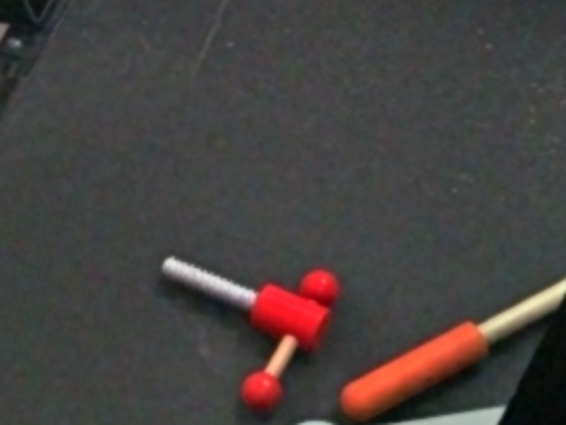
Input: How far from the camera would you say the orange handled screwdriver near (435, 356) is? A rough figure will do.
Output: Depth: 69 centimetres.
Input: From the camera's point of view, which is nearer: pixel (98, 16) or pixel (521, 316)?
Output: Pixel (521, 316) is closer.
Input: Estimate depth: pixel (46, 271). A rough figure will do.
Output: Roughly 75 centimetres from the viewpoint.
Input: How far is pixel (451, 66) from me, looking through this camera? A rough figure will do.
Output: About 83 centimetres.
Input: Please report the distance between the lens and pixel (467, 102). A rough figure will do.
Output: 81 centimetres from the camera.
Input: I need to know: is pixel (78, 263) over 130 centimetres from the camera?
Output: No.
Input: Estimate how far from the lens pixel (479, 261) is. A rough figure will do.
Output: Roughly 75 centimetres from the viewpoint.
